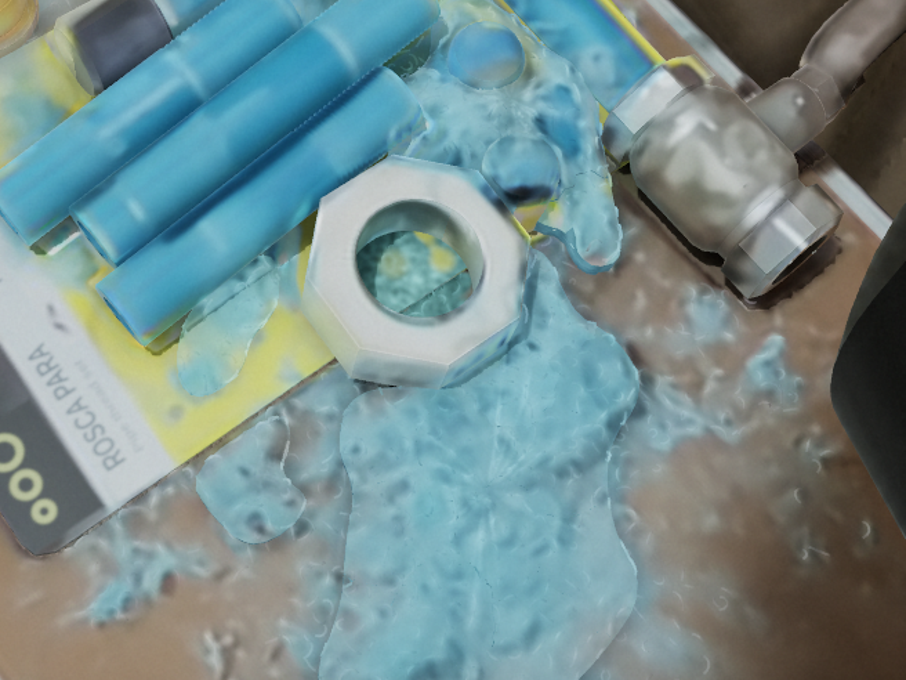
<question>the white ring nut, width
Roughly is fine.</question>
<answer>6 cm</answer>
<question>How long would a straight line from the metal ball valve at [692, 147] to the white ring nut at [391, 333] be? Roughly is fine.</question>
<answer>10 cm</answer>
